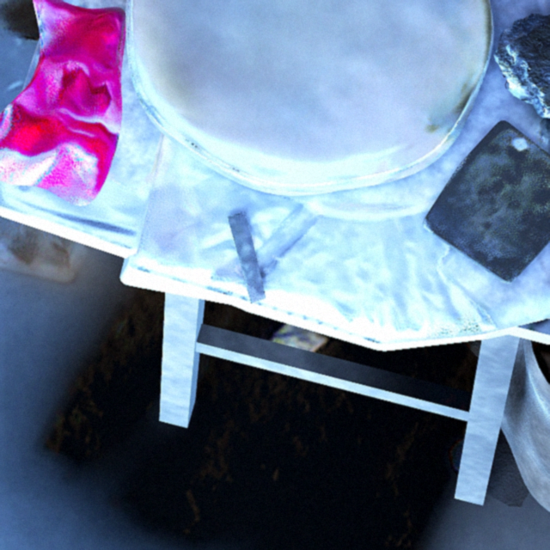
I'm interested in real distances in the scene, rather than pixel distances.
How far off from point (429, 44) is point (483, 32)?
5.9 centimetres

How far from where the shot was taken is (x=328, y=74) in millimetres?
1876

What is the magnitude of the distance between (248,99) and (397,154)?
0.535ft

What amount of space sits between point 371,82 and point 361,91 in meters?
0.01

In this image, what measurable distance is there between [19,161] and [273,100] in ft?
0.88

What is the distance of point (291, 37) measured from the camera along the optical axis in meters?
1.89

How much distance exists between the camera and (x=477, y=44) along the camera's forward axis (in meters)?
1.90

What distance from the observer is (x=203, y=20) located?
189.3 centimetres

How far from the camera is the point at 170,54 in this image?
6.159 feet

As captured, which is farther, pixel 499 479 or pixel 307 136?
pixel 499 479

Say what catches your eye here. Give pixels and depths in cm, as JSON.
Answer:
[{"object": "dark rectangular slab", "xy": [473, 203], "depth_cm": 184.5}, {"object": "narrow grey strip", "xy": [249, 268], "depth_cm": 181.2}]

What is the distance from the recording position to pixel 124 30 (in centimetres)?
190.9

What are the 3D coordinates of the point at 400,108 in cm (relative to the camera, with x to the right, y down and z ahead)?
(12.9, -17.1, 186.4)

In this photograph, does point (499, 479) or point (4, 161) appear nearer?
point (4, 161)

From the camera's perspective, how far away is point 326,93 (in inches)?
73.54

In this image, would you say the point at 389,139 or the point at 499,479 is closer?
the point at 389,139

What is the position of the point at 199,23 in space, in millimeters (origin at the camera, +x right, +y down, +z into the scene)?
(-79, -262, 1892)

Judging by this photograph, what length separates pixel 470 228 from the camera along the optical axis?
1.83 metres
